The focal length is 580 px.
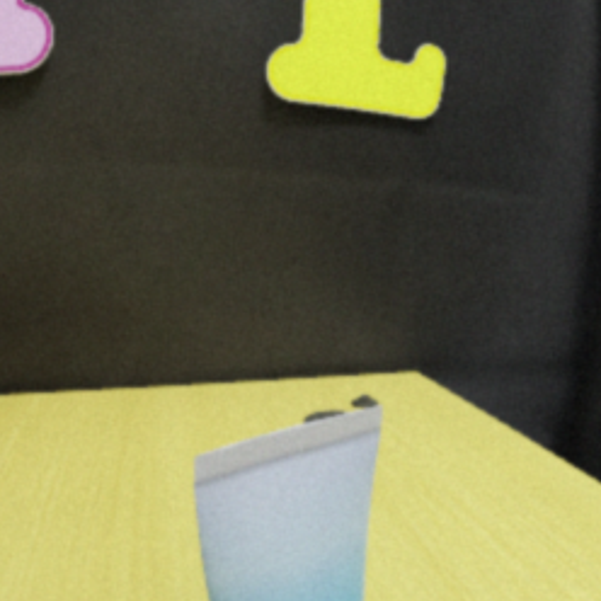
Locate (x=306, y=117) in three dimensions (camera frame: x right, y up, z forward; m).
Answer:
(0.005, 0.179, 0.552)

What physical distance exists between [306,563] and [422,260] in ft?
1.773

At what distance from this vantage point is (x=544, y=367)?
71.1 centimetres

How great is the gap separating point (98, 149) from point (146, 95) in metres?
0.066

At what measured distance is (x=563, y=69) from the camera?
63.9 cm

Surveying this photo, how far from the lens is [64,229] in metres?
0.524

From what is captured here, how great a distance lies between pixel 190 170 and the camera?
0.540 m

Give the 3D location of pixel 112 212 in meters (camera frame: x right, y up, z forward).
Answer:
(-0.178, 0.086, 0.532)

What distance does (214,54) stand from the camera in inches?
19.99

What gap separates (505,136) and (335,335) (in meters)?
0.302

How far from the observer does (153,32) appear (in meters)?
0.484

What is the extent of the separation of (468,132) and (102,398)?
485 mm

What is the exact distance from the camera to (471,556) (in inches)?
11.29

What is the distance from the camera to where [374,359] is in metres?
0.669

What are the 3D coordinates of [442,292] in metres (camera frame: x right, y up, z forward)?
(0.163, 0.011, 0.658)

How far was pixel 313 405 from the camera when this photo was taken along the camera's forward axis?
0.556m

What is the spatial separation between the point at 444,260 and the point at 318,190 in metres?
0.171
